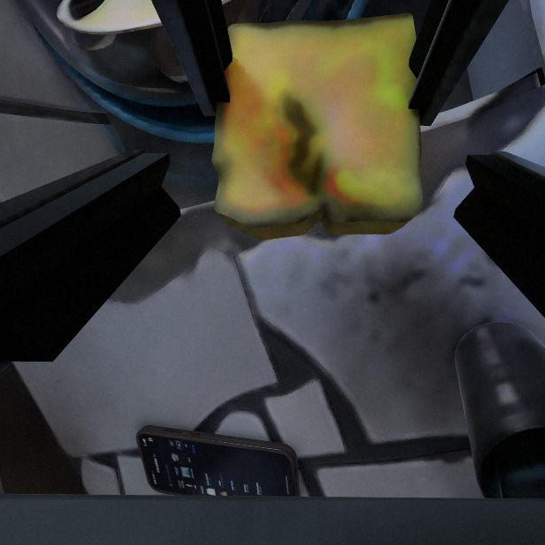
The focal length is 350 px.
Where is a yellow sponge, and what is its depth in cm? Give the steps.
Position in the image: (323, 114)
Opposite edges: (214, 133), (419, 122)
Apparent size = √((419 − 214)² + (133 − 122)²) = 205 px
Physical size ≈ 8.1 cm
Depth = focal length × physical size / apparent size = 350 × 8.1 / 205 = 13.8 cm
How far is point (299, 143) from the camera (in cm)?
13.9
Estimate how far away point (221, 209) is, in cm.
13.5
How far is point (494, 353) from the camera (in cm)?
21.2
